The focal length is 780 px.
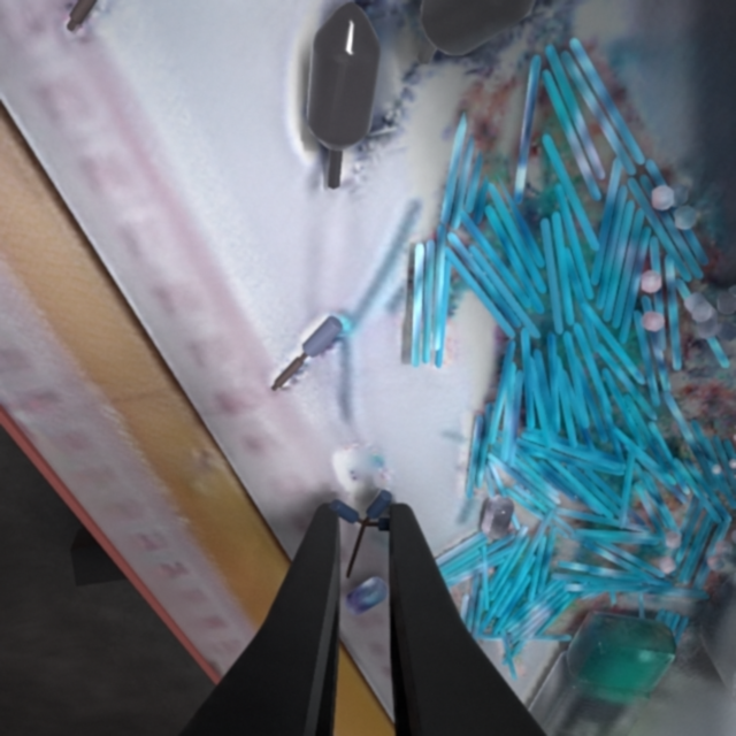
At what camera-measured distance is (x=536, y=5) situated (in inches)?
3.62

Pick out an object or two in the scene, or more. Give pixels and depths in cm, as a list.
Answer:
- beaded wire (344, 510): 12.6 cm

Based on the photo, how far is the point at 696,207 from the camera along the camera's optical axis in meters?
0.107

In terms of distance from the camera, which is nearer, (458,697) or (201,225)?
(458,697)

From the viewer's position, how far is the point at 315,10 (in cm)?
9.2

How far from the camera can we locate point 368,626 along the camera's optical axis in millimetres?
162

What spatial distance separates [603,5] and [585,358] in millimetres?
50

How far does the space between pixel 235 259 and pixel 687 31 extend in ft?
0.212

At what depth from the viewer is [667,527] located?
0.474ft

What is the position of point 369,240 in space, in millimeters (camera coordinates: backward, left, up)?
(-110, 0, 18)

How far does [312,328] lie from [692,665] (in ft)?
0.388

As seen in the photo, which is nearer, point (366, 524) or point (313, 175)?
point (313, 175)

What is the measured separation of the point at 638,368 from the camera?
0.404 ft

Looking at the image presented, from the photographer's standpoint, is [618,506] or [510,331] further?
[618,506]

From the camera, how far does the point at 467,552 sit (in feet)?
0.478

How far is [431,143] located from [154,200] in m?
0.038

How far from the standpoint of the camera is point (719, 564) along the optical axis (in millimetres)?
142

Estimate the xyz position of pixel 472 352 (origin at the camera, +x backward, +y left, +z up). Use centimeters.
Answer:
(-12.1, -1.6, 0.2)
